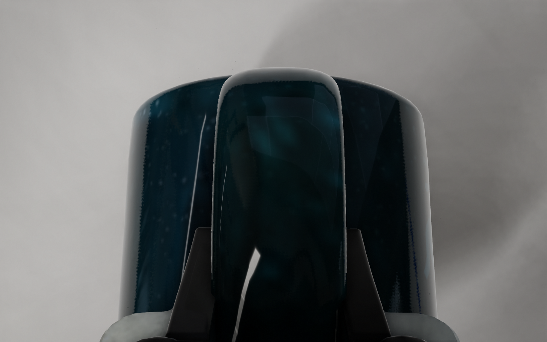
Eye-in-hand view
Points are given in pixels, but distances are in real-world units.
Operator: How far from the point at (x=84, y=19) is the point at (x=33, y=154)?
Robot: Roughly 6.6 cm in a straight line.
Operator: How much distance separates the camera from the point at (x=33, y=154)?
Robot: About 25.5 cm.
Operator: Taking depth into account, what's the distance between the point at (x=97, y=126) and the point at (x=26, y=49)?
Robot: approx 4.6 cm
Operator: Between the point at (x=127, y=22) and the point at (x=19, y=92), how far is it?
Robot: Just about 5.9 cm.
Operator: Quick one: depth of the point at (x=84, y=19)?
Robot: It's 24.6 cm away.
